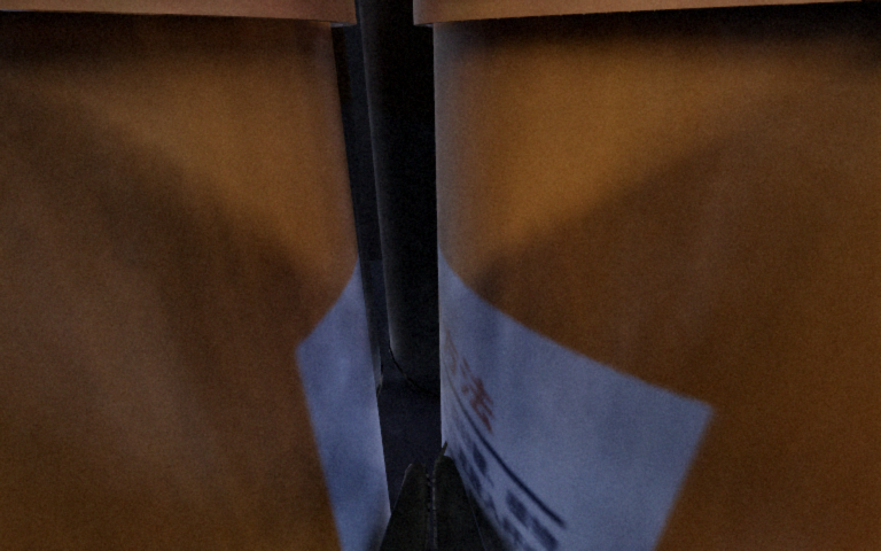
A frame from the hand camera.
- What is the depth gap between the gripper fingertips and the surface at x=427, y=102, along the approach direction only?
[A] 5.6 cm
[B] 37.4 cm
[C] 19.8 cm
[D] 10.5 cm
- D
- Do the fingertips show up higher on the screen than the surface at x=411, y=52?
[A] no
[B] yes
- A
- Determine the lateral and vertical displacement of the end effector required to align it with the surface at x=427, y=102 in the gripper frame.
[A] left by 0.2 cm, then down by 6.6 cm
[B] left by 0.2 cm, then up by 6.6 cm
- B
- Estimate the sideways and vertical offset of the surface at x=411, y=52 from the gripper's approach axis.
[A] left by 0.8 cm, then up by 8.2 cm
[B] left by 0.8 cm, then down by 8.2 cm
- A
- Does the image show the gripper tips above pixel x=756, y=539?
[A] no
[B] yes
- B
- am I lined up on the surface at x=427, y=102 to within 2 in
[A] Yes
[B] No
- B
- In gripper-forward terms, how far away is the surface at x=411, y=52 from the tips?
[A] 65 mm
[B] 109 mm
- B
